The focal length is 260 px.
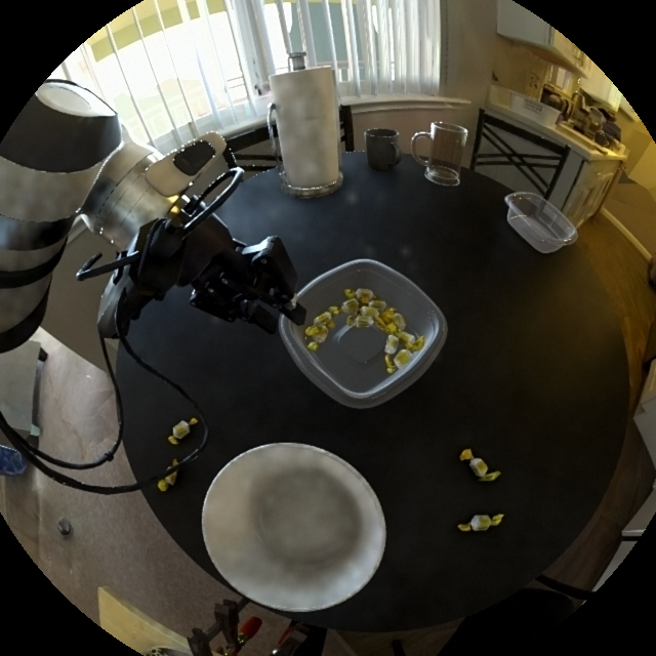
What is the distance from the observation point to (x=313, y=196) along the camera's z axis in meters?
0.54

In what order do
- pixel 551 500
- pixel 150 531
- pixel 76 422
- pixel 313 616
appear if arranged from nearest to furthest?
pixel 313 616 → pixel 551 500 → pixel 150 531 → pixel 76 422

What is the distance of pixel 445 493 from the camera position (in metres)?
0.23

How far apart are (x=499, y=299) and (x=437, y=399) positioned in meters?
0.21

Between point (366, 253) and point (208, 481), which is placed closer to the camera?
point (208, 481)

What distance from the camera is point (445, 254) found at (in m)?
0.41

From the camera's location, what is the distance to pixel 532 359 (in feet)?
0.96

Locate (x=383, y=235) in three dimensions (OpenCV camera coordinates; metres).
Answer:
(0.103, -0.170, 0.448)

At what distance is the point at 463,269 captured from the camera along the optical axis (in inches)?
15.39

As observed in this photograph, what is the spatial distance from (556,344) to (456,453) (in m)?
0.25

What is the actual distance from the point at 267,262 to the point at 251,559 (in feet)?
0.94

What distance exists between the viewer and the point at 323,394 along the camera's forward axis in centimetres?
30.6

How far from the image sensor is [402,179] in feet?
1.85

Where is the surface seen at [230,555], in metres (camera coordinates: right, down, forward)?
(-0.092, 0.213, 0.164)

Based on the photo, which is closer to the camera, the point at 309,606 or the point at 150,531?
the point at 309,606

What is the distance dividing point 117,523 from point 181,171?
5.210ft

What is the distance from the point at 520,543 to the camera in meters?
0.17
